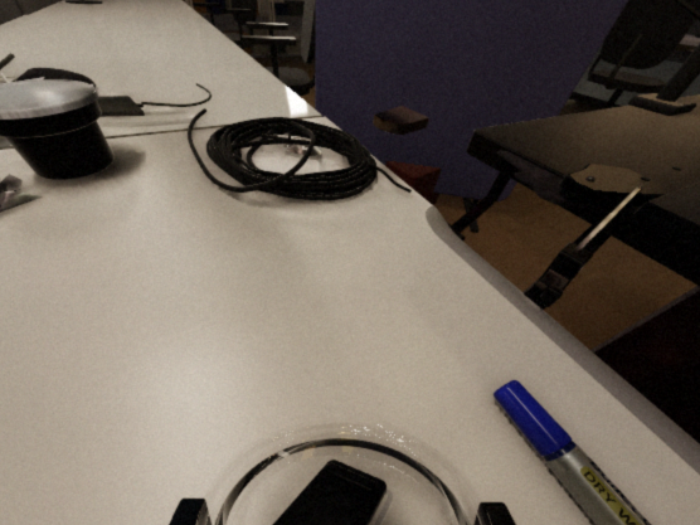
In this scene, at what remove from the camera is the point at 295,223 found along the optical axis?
11.01 inches

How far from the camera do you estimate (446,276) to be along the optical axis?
0.814 feet

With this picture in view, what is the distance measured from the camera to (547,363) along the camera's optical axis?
0.198 meters

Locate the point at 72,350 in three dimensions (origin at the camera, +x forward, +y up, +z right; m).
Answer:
(0.163, -0.059, -0.185)

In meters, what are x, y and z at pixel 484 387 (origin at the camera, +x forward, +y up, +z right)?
(0.180, -0.082, 0.087)

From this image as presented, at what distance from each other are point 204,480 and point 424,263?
0.727 ft

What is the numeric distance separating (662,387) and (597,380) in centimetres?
40.7

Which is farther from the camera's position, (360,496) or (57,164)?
(57,164)

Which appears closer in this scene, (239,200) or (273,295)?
(273,295)

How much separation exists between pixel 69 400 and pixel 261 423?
0.114m

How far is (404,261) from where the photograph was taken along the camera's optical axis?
0.256 metres

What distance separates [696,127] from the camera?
380 mm

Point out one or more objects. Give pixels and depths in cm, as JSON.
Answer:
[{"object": "round black container", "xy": [57, 107], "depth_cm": 24.8}, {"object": "portable drive", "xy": [124, 108], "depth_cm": 44.0}]

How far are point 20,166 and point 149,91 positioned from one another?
0.335 m

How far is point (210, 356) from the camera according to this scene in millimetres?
171

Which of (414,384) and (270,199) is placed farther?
(270,199)

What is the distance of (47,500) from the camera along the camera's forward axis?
114 millimetres

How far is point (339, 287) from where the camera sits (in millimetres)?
225
